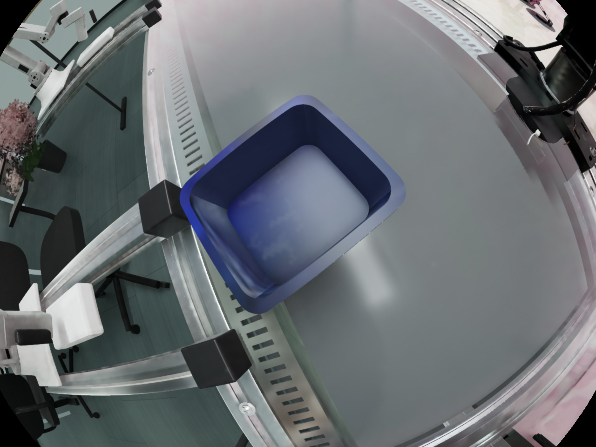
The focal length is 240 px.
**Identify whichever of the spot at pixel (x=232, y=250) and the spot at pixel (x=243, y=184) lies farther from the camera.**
the spot at pixel (x=243, y=184)

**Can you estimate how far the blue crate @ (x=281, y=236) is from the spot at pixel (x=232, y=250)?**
3.7 cm

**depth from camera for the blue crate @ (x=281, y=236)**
16.6 cm

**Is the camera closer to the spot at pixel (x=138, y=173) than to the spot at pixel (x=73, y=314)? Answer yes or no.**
no

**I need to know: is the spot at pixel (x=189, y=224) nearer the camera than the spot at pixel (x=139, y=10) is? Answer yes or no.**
yes

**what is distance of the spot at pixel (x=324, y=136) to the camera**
15.3 cm

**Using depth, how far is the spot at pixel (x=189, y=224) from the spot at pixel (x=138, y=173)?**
137.5 cm

